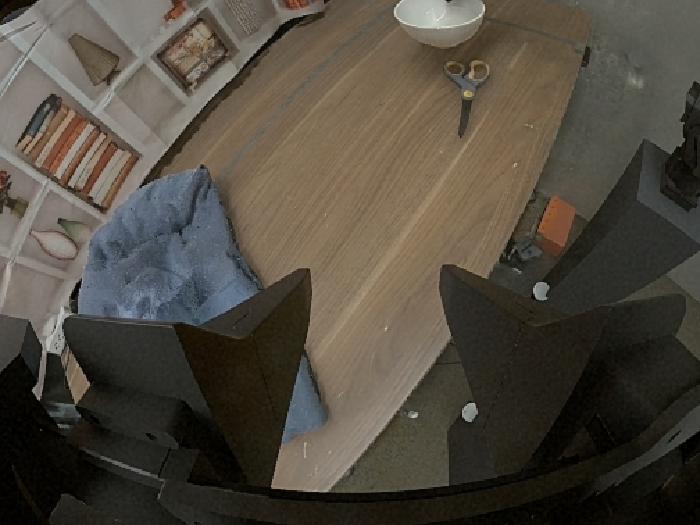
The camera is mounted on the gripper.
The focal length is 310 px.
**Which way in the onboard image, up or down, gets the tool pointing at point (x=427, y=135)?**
Up

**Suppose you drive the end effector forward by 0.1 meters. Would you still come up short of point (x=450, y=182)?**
Yep

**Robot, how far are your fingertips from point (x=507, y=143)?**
0.388 meters

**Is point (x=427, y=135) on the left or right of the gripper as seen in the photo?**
Right

